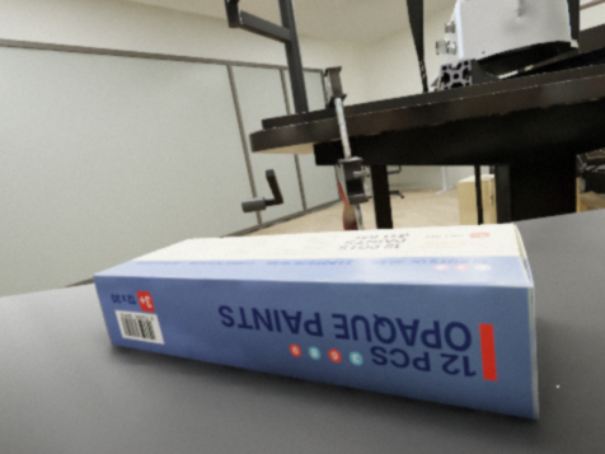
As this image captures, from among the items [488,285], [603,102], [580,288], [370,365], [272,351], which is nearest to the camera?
[488,285]

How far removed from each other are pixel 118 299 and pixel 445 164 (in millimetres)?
379

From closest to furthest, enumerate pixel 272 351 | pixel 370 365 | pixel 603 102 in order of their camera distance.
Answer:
pixel 370 365 → pixel 272 351 → pixel 603 102

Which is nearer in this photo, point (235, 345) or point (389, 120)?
point (235, 345)

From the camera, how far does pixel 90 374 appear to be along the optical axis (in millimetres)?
170

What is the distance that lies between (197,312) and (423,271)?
10.1 cm

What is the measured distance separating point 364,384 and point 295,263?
0.054 m

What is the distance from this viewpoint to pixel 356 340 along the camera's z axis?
0.396 feet

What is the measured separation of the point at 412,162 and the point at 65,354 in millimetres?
382

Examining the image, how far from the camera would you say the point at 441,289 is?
0.335ft

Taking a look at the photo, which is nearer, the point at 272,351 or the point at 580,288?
the point at 272,351

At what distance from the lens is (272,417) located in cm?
12.0

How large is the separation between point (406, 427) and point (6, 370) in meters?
0.211

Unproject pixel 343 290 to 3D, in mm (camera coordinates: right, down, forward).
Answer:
(14, 22, 118)

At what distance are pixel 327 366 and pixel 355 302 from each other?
0.103ft

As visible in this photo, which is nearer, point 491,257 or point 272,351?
point 491,257

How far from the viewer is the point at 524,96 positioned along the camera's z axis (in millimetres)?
340

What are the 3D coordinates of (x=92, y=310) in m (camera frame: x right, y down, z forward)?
(-0.160, 0.064, 0.263)

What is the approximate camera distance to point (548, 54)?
0.460 metres

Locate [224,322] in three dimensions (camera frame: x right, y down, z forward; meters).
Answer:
(-0.034, 0.042, 0.150)

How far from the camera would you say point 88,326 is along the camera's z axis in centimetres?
23.4

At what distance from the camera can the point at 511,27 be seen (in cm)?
42.2

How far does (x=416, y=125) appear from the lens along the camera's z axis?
0.351m
